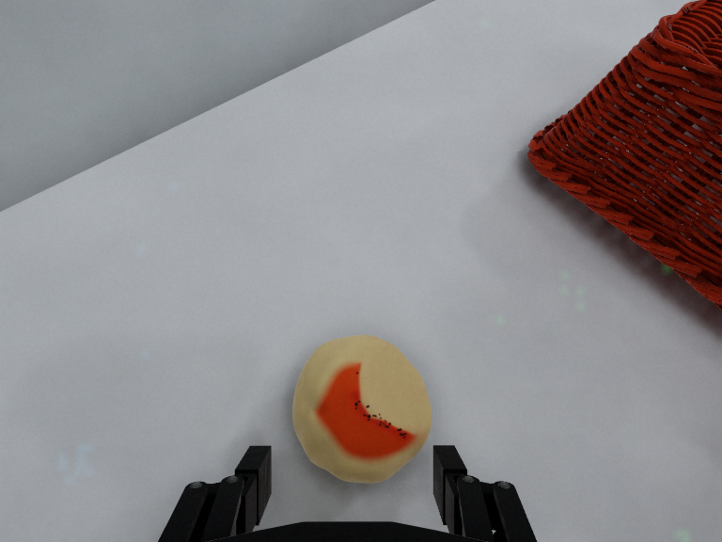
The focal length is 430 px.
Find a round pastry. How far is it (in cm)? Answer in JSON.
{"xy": [388, 418], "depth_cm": 16.1}
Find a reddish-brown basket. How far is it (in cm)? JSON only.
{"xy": [693, 262], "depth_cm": 21.9}
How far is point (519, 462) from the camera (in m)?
0.200
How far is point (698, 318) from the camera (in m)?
0.234
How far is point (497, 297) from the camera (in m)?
0.241
